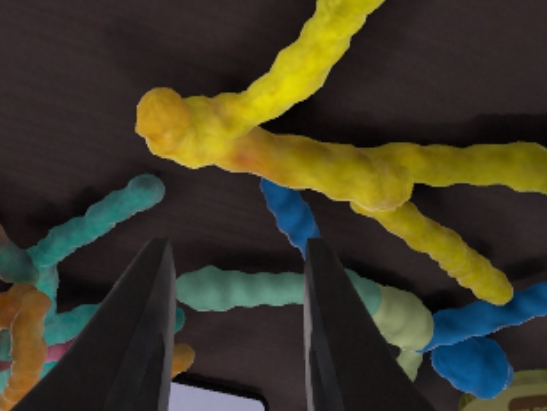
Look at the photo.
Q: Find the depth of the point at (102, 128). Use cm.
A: 15.7 cm
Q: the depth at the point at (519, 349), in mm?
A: 243 mm
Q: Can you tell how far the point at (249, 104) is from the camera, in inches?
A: 5.2 in
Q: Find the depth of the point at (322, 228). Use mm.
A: 187 mm
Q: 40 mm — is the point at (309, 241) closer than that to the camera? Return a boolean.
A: false
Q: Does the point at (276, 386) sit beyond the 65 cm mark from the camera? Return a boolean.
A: false
